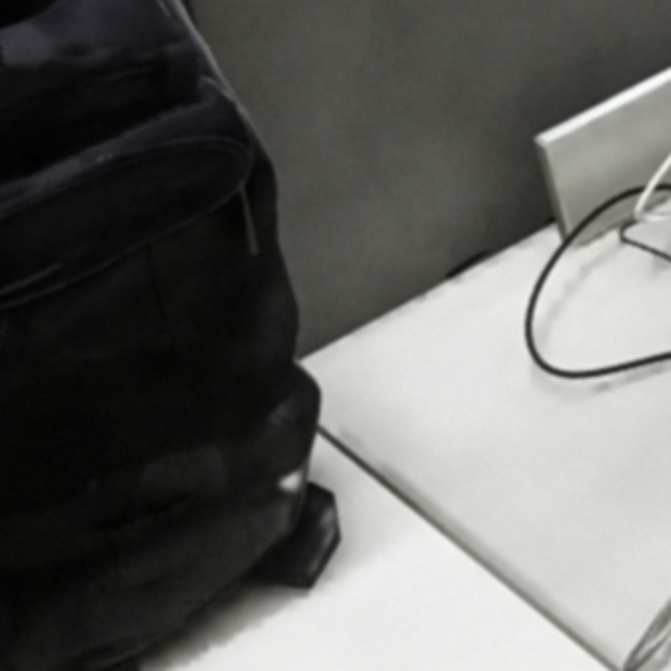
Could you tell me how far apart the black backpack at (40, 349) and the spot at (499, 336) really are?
0.45 m
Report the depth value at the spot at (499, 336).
1.49 m
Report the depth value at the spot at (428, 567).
1.28 m
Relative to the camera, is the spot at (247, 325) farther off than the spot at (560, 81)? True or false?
false
